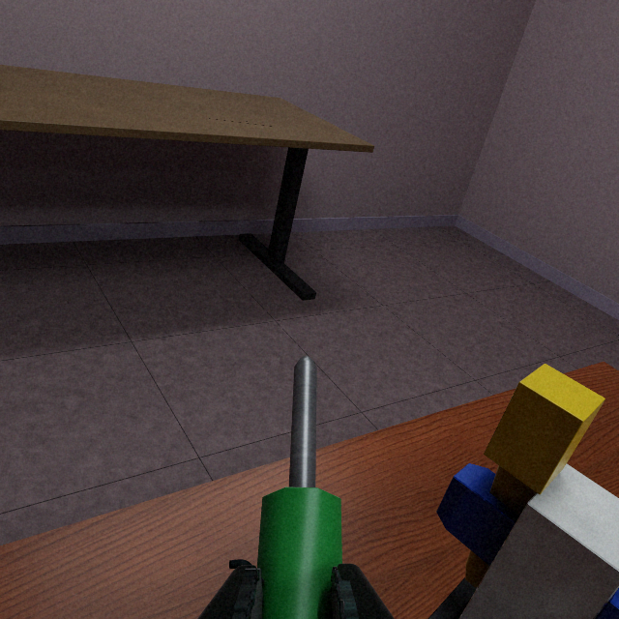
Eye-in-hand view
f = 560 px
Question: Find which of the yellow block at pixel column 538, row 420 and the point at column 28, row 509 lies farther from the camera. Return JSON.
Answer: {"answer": "point at column 28, row 509"}

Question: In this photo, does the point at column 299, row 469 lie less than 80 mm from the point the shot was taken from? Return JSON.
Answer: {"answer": false}

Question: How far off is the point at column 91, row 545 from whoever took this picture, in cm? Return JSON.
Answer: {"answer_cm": 48.8}

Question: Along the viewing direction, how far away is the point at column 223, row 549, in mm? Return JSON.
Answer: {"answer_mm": 513}

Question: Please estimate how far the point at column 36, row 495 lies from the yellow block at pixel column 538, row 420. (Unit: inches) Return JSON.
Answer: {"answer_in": 59.0}

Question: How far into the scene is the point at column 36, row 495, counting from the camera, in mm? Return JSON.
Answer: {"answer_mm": 1372}

